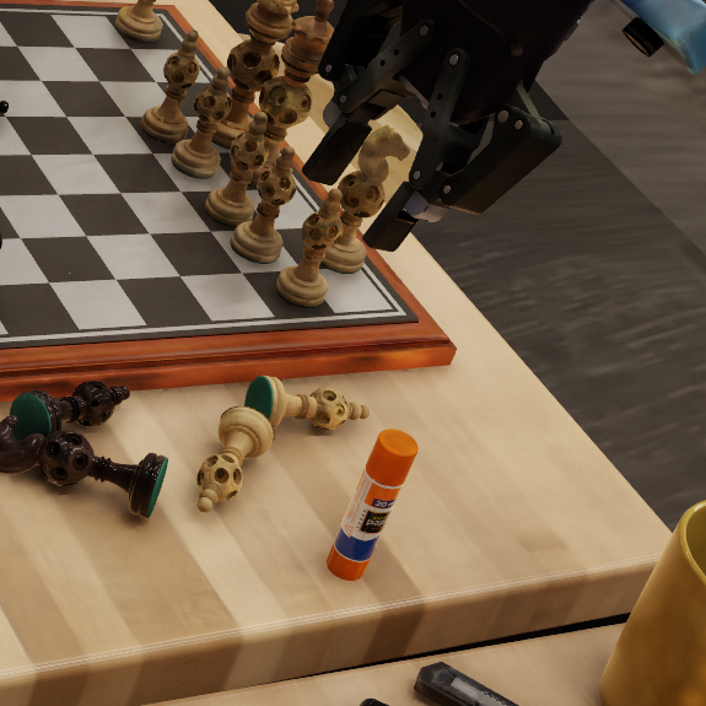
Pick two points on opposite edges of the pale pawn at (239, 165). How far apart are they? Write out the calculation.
True size: about 6.3 cm
Edges: (225, 225), (251, 121)
Apparent size = sqrt((251 - 225)^2 + (225 - 121)^2) = 107 px
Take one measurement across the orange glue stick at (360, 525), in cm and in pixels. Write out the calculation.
True size: about 2.0 cm
Edges: (342, 518), (380, 534)
Apparent size = sqrt((380 - 342)^2 + (534 - 518)^2) = 41 px
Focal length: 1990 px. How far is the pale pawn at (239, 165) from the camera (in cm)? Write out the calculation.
Depth = focal length * true size / apparent size = 1990 * 6.3 / 107 = 117.2 cm
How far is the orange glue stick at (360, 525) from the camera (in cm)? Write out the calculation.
Depth = focal length * true size / apparent size = 1990 * 2.0 / 41 = 97.1 cm
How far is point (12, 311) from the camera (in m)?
1.01
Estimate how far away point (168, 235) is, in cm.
111.4
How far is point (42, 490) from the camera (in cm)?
94.1
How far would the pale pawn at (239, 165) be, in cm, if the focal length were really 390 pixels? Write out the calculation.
Depth = focal length * true size / apparent size = 390 * 6.3 / 107 = 23.0 cm
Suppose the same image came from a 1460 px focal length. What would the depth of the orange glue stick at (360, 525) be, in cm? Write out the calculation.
Depth = focal length * true size / apparent size = 1460 * 2.0 / 41 = 71.2 cm
